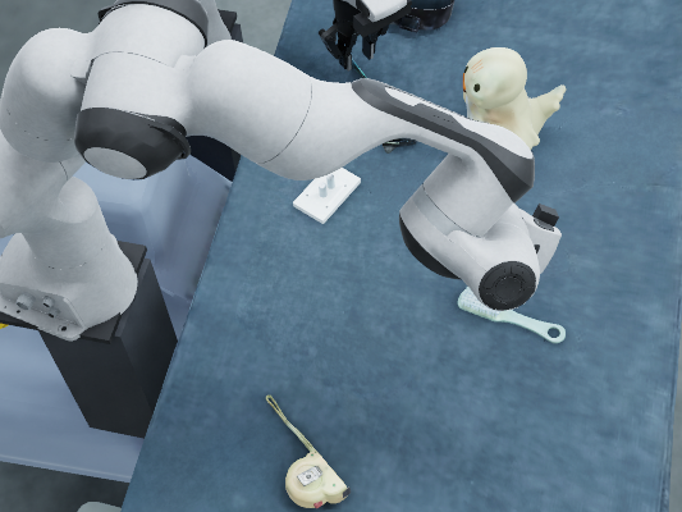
The white flat board near (320, 196) lies at roughly 1.91 meters from the camera.
Between the spot at (511, 35) and the tape measure near (306, 472), the object deeper in the scene is the spot at (511, 35).
Checking the spot at (81, 128) against the black head strap near (410, 22), the one with less depth is the spot at (81, 128).
Depth comparison of the spot at (155, 71) and the yellow plush duck near (494, 88): the farther is the yellow plush duck near (494, 88).
Of the spot at (40, 27) and the light green brush near (483, 311), the shallower in depth is the light green brush near (483, 311).
Relative to the camera, the spot at (247, 446) sits at a depth of 1.70 meters.
